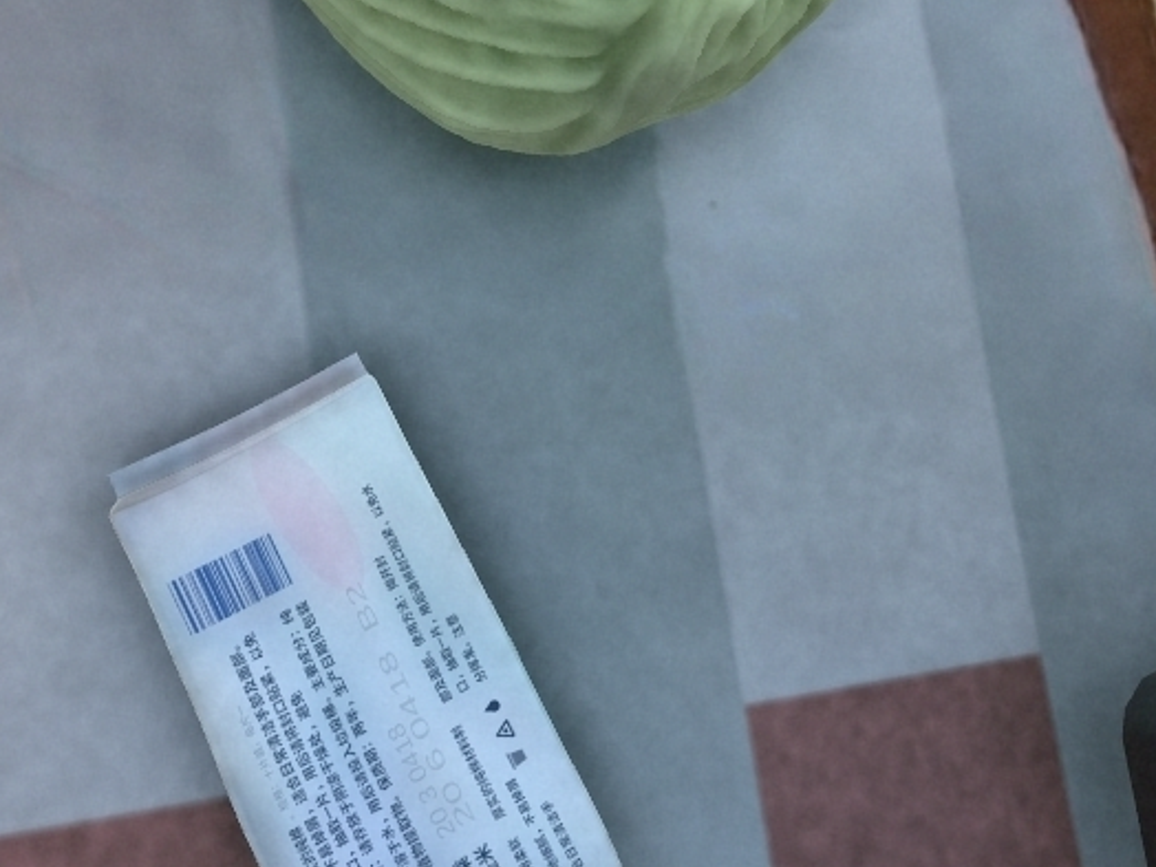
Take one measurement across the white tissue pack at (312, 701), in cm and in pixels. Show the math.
Actual size ≈ 4.3 cm
Edge pixels: (212, 751), (496, 612)
Apparent size = sqrt((496 - 212)^2 + (751 - 612)^2) = 316 px
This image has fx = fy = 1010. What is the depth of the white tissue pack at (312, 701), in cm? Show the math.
Depth = focal length * actual size / apparent size = 1010 * 4.3 / 316 = 13.7 cm
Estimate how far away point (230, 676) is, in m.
0.136
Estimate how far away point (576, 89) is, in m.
0.133
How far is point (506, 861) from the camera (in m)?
0.138
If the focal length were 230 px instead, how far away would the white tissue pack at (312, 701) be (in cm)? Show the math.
Depth = focal length * actual size / apparent size = 230 * 4.3 / 316 = 3.1 cm
